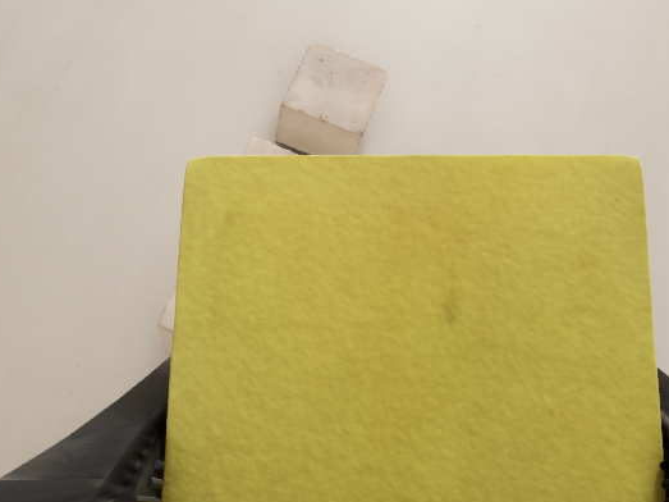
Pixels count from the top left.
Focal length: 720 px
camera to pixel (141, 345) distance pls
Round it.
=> The depth is 32 cm.
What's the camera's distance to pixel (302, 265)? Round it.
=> Its depth is about 9 cm.
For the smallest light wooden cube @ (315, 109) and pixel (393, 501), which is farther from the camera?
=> It would be the smallest light wooden cube @ (315, 109).
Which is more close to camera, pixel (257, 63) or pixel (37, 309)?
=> Pixel (37, 309), by the look of it.
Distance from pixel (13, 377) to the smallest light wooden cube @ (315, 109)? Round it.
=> Straight line: 17 cm.
